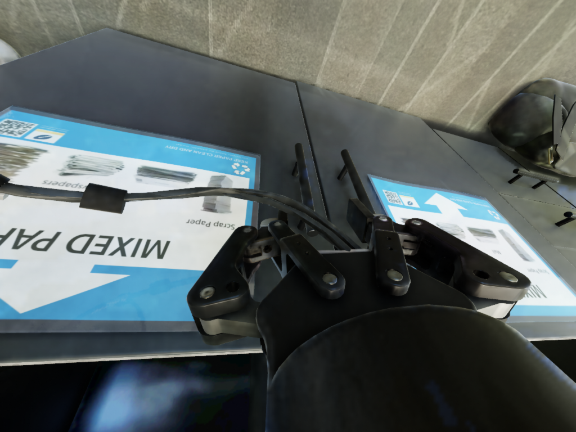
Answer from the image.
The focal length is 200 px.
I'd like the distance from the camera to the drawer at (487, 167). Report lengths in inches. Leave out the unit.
21.7

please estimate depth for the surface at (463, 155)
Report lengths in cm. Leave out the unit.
56.4

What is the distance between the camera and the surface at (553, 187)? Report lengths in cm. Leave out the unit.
59.2

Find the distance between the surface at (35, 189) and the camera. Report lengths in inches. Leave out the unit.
3.7

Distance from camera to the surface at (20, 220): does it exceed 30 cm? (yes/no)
No.

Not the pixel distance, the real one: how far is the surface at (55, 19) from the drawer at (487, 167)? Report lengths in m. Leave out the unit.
1.171

